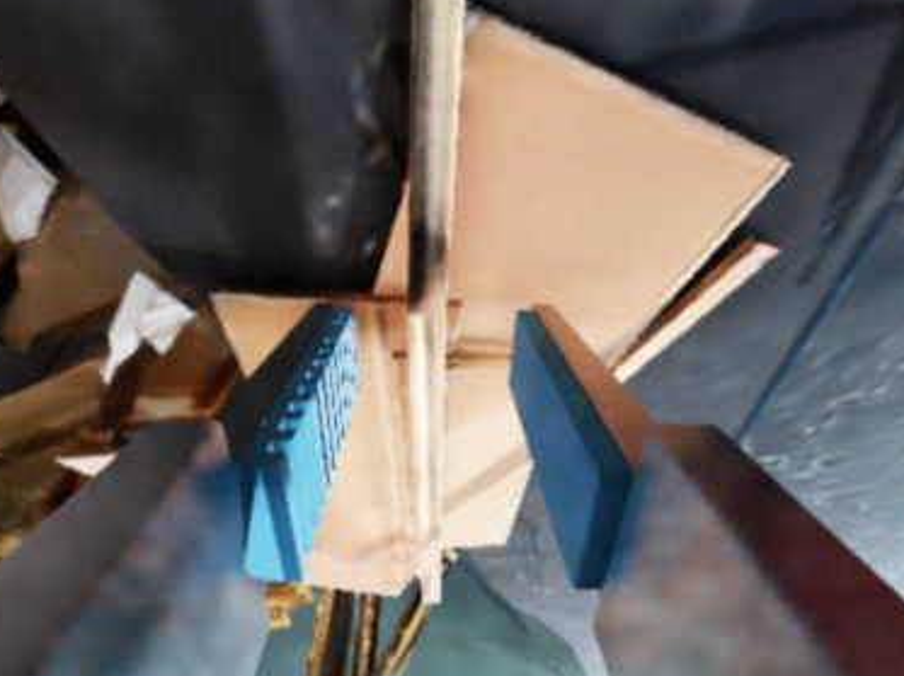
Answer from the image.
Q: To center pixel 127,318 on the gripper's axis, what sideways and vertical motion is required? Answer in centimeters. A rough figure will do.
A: 17cm left, 5cm down
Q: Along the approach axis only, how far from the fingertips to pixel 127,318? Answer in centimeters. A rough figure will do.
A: 17cm
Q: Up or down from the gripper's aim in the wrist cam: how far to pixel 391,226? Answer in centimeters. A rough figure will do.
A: 2cm up
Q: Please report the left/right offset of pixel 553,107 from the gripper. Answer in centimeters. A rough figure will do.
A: 2cm right
